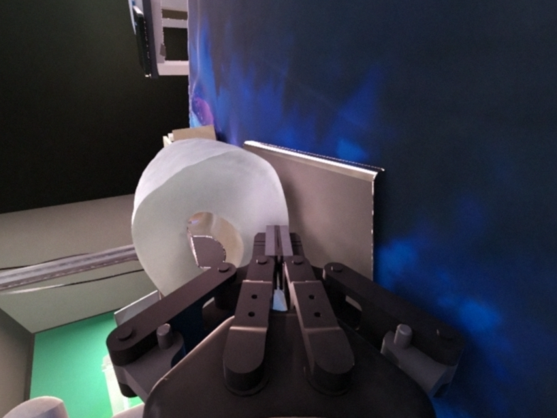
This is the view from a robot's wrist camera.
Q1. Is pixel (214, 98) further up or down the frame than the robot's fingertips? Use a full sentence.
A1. Pixel (214, 98) is further up in the frame.

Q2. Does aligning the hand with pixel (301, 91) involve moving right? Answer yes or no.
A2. Yes

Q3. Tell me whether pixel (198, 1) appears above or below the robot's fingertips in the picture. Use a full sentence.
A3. Pixel (198, 1) appears above the robot's fingertips in the picture.

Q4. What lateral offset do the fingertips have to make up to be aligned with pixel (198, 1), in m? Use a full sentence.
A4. The lateral move that lines the hand up with pixel (198, 1) is 0.091 m to the left.

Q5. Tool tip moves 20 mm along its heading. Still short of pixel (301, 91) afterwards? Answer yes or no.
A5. Yes

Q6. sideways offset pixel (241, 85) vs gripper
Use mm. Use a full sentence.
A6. The TCP must translate sideways to align with pixel (241, 85), by 31 mm to the left.

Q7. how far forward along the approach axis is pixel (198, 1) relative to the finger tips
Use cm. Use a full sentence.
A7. The approach-axis offset between the TCP and pixel (198, 1) is 27.3 cm.

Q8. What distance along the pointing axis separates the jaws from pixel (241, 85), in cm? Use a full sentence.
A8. The forward distance from the fingertips along the approach axis to pixel (241, 85) is 14.5 cm.

